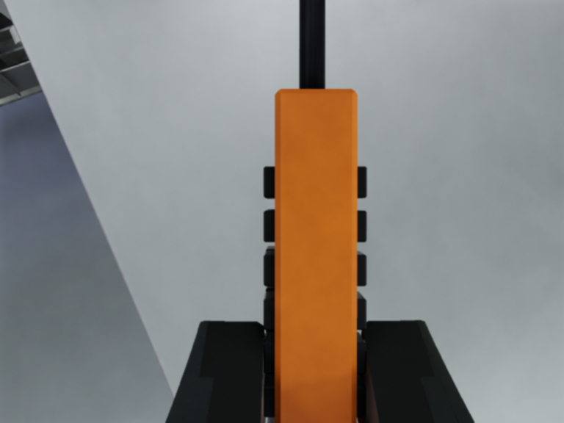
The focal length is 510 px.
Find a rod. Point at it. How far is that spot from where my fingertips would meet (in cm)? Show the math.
Where the fingertips would meet: at (310, 353), depth ≈ 10.1 cm
Rod: at (324, 344), depth ≈ 8.6 cm
Ahead = object depth - fingertip depth = 8.6 - 10.1 = -1.5 cm
Right of the fingertips ≈ 0.1 cm
Down from the fingertips ≈ -0.6 cm
Straight-line distance = sqrt(ahead^2 + right^2 + down^2) = sqrt((-1.5)^2 + 0.1^2 + (-0.6)^2) = 1.6 cm
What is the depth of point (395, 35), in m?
0.273
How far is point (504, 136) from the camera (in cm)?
27.3
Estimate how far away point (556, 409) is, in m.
0.269
